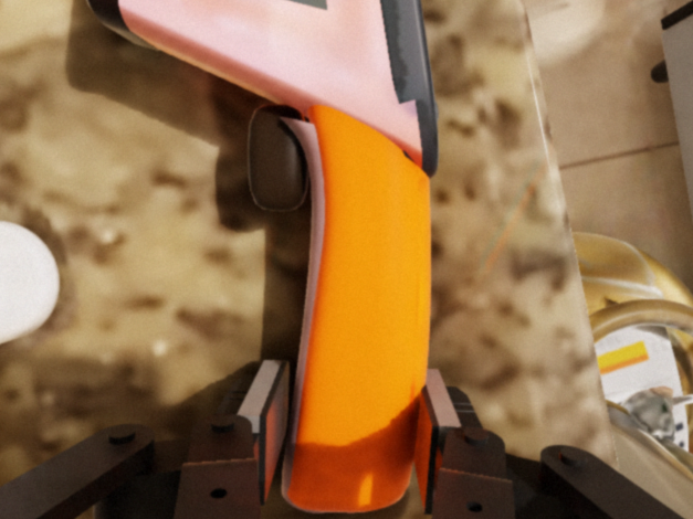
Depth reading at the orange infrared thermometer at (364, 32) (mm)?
114
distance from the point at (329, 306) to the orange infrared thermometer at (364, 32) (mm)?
61
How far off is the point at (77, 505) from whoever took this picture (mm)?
89
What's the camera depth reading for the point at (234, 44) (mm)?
116
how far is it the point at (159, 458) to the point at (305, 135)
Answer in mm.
76
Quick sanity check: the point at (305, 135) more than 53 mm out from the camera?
Yes
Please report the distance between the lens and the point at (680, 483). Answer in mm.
405
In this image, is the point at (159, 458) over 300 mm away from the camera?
No
